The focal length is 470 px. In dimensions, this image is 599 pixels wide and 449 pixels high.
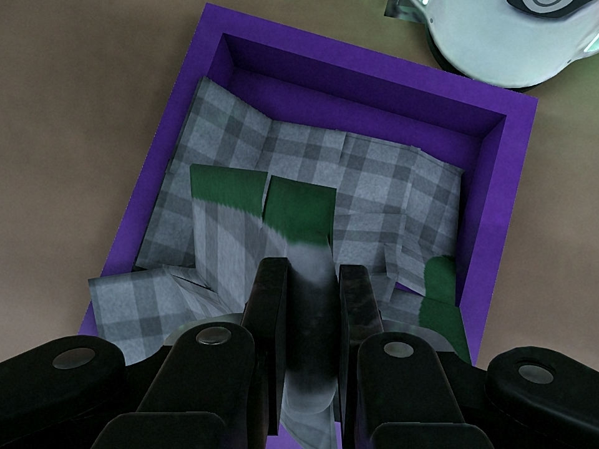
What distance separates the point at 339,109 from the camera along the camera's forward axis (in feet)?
1.434

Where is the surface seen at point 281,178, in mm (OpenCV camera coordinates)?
(-5, -13, 137)

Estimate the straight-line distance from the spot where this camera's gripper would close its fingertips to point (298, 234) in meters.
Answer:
0.015

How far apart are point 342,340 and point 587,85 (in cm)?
45.6

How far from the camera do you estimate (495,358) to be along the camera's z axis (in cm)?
6.6

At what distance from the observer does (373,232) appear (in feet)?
1.190

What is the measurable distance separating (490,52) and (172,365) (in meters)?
0.395

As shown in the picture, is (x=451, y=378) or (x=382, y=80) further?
(x=382, y=80)

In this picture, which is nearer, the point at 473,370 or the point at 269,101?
the point at 473,370

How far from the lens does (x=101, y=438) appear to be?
0.152 feet

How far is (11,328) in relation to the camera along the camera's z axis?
1.372 feet

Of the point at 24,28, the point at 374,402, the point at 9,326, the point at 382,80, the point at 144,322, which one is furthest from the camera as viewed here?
the point at 24,28

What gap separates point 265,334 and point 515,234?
39.1cm

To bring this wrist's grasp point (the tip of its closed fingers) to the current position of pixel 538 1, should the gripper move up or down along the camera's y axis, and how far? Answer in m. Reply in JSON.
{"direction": "up", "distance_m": 0.169}

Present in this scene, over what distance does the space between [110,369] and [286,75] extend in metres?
0.397

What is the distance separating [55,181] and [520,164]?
400mm

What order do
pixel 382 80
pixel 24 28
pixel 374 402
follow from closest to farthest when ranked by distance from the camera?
pixel 374 402 < pixel 382 80 < pixel 24 28

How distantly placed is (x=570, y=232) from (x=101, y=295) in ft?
1.280

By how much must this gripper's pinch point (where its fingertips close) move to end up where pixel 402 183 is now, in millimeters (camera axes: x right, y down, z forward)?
(84, -52, 280)

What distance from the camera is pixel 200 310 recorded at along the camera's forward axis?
29.1 cm

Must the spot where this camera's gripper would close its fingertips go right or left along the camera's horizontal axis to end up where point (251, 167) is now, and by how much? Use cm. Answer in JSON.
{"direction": "left", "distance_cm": 4.3}

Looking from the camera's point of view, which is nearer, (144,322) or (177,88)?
(144,322)

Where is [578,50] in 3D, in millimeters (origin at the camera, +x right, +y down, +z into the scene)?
(238, -149, 391)

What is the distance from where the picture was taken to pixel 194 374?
6.2 centimetres

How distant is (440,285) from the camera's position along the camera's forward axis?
330mm

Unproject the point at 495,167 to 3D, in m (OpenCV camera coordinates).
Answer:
(0.154, -0.045, 0.365)

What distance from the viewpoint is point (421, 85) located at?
0.379m
